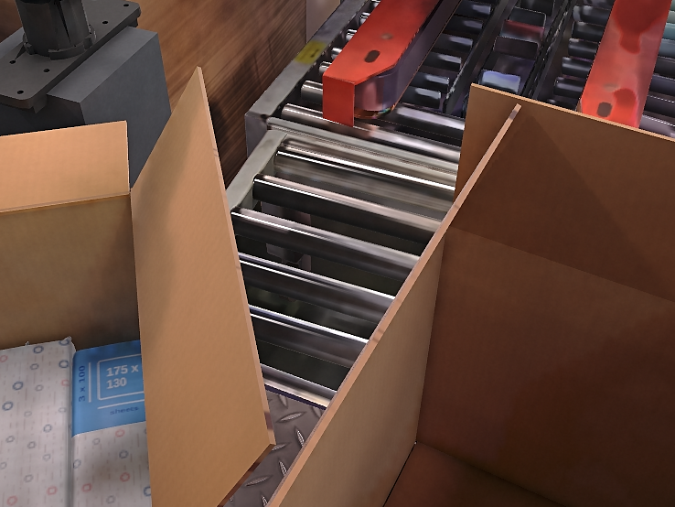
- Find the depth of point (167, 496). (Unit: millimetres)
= 440
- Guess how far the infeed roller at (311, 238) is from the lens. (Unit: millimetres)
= 1074
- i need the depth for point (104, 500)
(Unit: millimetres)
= 631
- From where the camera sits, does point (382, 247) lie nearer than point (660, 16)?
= yes
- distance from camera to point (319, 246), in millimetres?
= 1071
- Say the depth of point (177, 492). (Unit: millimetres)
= 430
